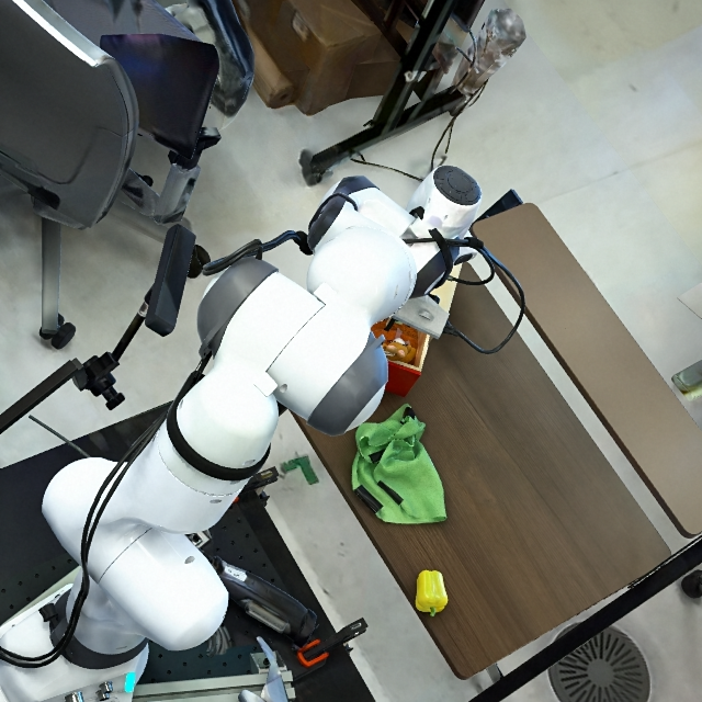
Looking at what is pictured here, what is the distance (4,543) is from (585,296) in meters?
1.03

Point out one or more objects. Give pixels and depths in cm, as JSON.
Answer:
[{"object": "yellow bell pepper", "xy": [426, 588], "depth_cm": 218.5}, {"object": "plush toy", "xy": [407, 353], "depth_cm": 232.8}, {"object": "green cloth", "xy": [387, 448], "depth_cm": 230.0}]

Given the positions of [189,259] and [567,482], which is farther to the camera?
[567,482]

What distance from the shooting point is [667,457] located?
2.33m

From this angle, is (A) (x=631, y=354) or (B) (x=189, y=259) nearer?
(B) (x=189, y=259)

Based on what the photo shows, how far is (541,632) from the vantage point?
7.386ft

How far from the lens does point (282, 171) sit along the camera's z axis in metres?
3.46

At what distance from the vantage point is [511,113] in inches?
148.55

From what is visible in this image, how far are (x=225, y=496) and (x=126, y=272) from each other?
5.679 feet

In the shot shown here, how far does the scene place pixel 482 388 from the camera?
8.041 feet

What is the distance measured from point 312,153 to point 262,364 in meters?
2.07

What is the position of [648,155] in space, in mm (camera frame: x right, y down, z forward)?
(784, -516, 3842)

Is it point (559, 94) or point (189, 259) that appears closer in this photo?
point (189, 259)

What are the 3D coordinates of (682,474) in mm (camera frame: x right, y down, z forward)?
(527, 196, 2318)

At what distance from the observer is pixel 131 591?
1.62m

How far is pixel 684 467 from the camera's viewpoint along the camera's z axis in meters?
2.33

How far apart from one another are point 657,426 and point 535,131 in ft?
5.16

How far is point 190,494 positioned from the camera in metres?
1.52
